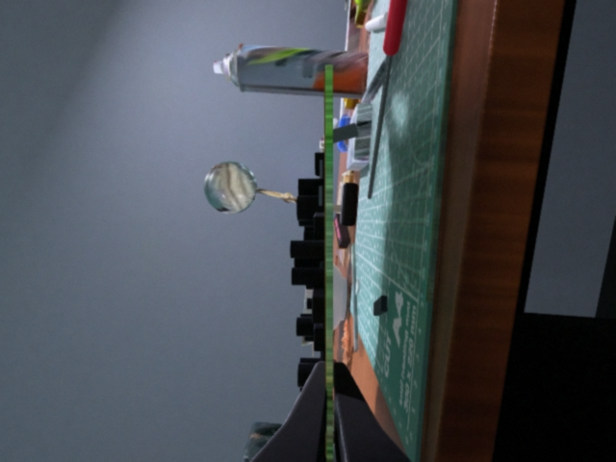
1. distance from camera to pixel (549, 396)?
That's 42.9 centimetres.
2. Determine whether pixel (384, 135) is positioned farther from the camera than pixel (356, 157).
No
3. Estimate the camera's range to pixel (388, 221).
Roughly 19.2 centimetres.
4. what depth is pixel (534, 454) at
Maybe 33.1 centimetres.
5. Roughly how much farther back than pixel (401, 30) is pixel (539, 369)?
30.6 centimetres, approximately.
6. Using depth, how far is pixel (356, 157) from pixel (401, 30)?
Looks like 10.5 centimetres.
